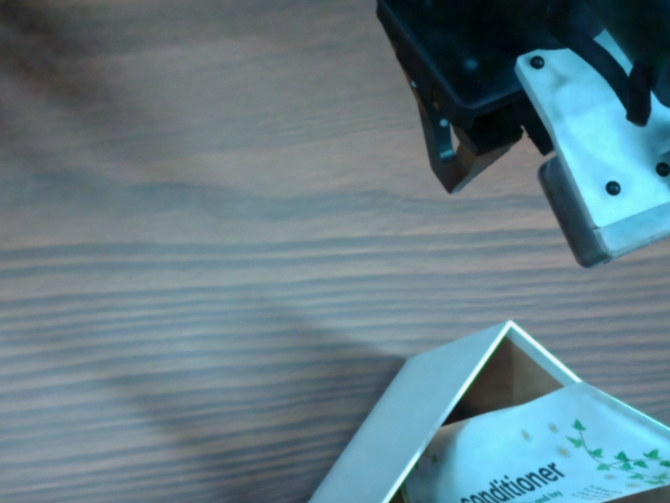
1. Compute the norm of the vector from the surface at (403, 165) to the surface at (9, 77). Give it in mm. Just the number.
195
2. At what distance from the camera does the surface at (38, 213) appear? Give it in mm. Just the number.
1049
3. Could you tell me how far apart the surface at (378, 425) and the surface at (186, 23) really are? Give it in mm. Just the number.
207
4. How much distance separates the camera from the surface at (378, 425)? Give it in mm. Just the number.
1064
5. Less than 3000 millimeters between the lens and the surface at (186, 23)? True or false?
True
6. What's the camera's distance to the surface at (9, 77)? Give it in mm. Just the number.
1057
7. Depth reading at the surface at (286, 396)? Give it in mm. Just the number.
1079
